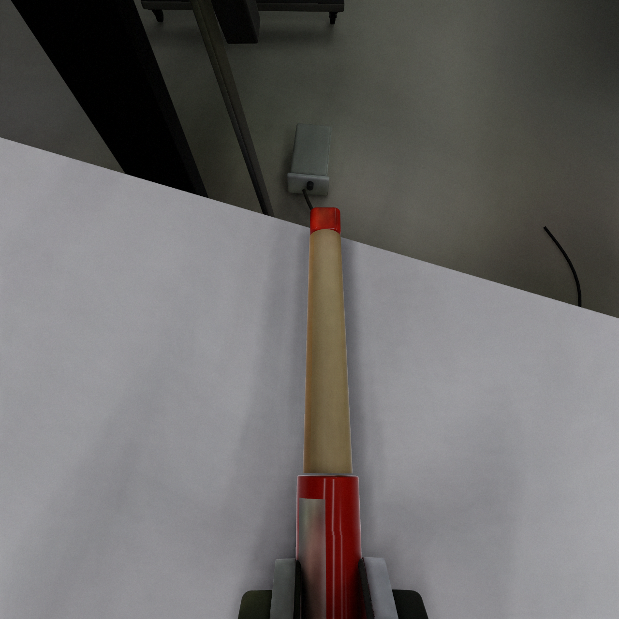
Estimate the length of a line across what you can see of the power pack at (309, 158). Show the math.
Actual span ≈ 9.7 cm
Endpoints: (292, 157), (328, 161)
Span in pixels = √((328 - 292)² + (161 - 157)²) = 36 px
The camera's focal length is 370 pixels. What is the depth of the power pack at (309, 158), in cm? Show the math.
Depth = focal length · actual span / span in pixels = 370 · 9.7 / 36 = 99.7 cm
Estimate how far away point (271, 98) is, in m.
1.14
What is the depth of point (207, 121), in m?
1.11
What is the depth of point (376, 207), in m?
1.02
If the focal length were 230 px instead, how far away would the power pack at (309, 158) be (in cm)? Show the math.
Depth = focal length · actual span / span in pixels = 230 · 9.7 / 36 = 62.0 cm
